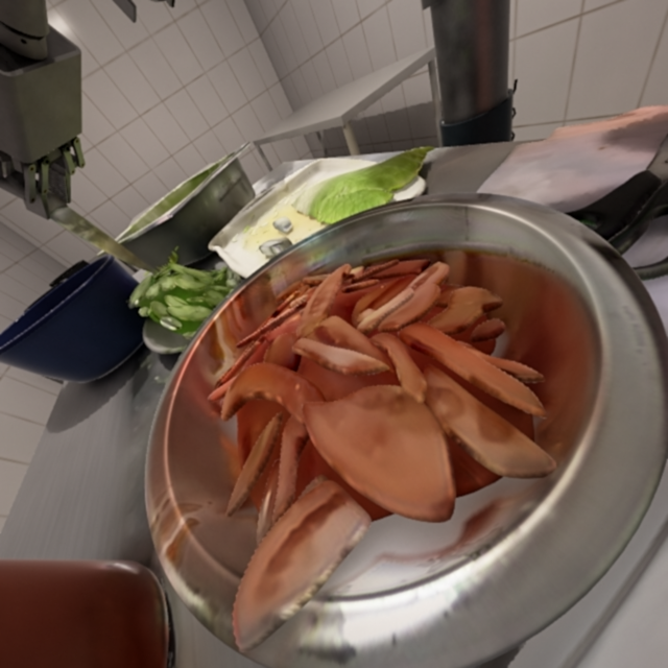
How much does the tomato slice at (457, 362) measure along its longest side (m)? No need to be exact. 0.06 m.
